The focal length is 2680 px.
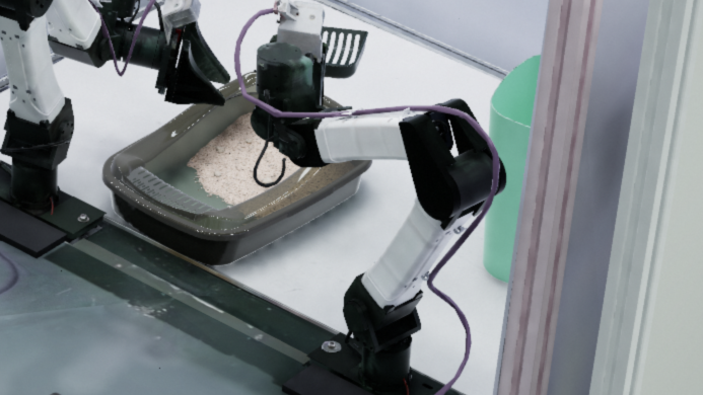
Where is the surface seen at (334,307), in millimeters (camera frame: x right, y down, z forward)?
(-23, 147, 3573)

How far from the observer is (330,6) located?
4310mm

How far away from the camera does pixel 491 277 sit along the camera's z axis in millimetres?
3662

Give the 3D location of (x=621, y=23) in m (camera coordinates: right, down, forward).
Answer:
(0.283, -0.183, 2.815)

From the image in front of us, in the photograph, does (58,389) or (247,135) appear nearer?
(58,389)

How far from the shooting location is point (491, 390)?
3.443 metres

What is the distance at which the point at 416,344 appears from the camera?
11.533 feet

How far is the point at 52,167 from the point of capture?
3647 millimetres

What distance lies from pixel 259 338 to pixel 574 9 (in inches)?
38.67

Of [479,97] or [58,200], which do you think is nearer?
[58,200]

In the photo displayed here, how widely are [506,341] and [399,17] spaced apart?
1.429 metres

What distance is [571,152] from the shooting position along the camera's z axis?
276.6cm

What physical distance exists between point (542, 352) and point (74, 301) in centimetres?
85.1

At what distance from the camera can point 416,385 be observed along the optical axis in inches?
134.14

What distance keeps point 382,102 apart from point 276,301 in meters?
0.557

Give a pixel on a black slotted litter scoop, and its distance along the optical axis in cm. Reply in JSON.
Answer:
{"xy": [339, 73], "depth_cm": 361.7}

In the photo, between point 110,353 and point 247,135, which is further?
point 247,135

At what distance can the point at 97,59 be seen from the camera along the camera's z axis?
12.121ft
